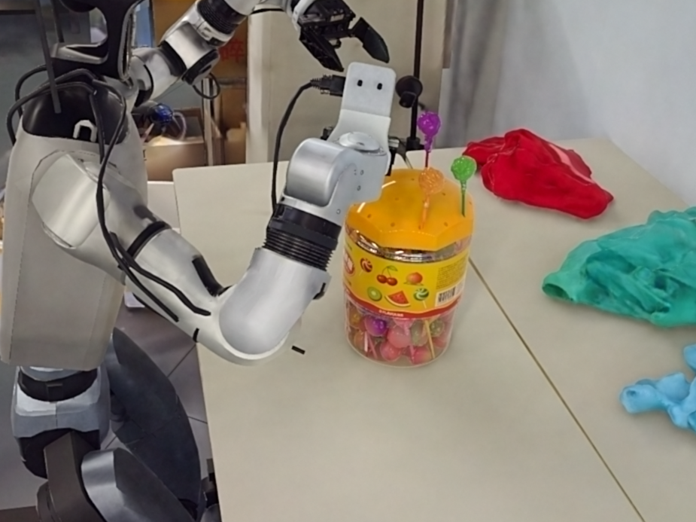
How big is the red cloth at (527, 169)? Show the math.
Actual span ≈ 26.8 cm
Opposite edges: (467, 144), (607, 203)
Span in pixels = √((607 - 467)² + (203 - 144)²) = 152 px
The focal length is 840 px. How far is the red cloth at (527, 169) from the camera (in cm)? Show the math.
Depth = focal length × actual span / span in pixels = 840 × 26.8 / 152 = 148.1 cm
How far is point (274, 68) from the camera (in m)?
1.931
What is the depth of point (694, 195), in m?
1.379
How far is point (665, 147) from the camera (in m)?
1.445
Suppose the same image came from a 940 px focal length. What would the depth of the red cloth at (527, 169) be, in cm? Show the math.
Depth = focal length × actual span / span in pixels = 940 × 26.8 / 152 = 165.7 cm
